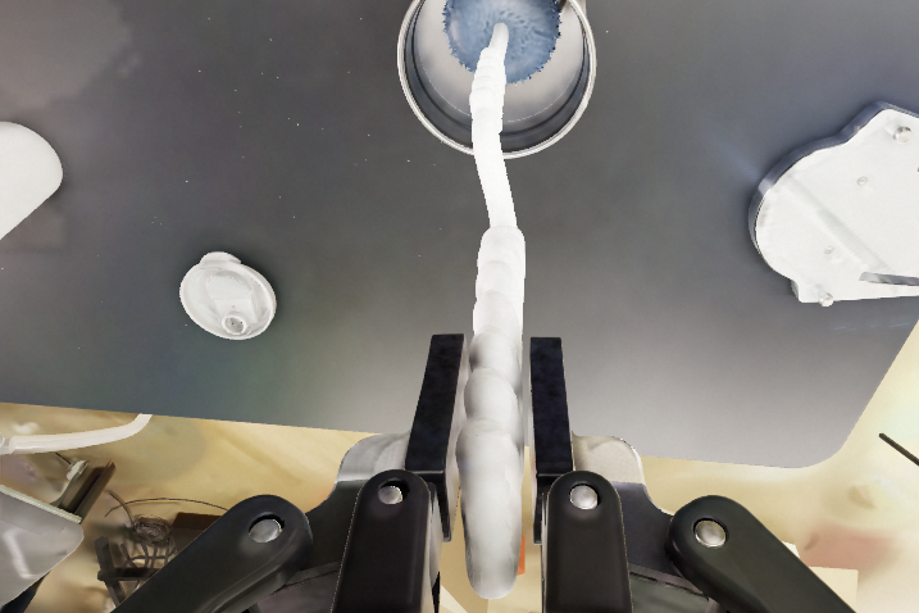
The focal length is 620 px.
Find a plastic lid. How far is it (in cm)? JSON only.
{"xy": [230, 284], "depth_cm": 59.3}
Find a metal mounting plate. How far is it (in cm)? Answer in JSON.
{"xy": [813, 203], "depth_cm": 53.1}
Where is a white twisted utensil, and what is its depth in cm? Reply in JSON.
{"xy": [510, 18], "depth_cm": 29.5}
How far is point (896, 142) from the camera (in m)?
0.500
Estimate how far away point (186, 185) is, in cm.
54.8
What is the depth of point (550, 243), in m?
0.579
